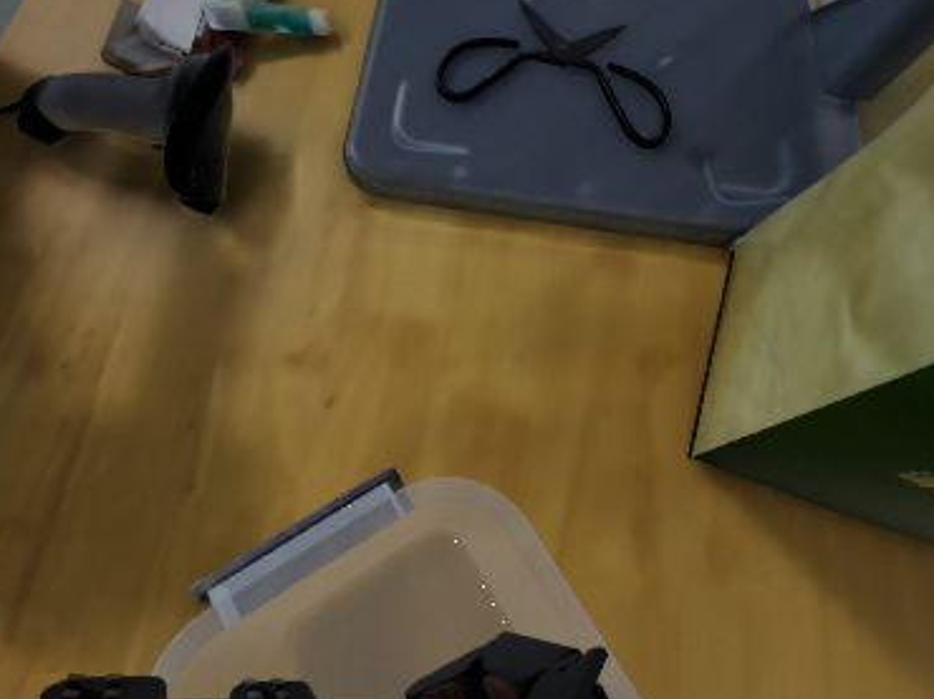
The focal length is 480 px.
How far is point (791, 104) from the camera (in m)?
0.43
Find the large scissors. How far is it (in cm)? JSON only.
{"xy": [569, 56], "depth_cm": 41.7}
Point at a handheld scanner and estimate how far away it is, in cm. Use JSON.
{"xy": [155, 117], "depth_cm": 33.3}
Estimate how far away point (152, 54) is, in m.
0.41
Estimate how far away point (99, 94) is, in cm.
33.3
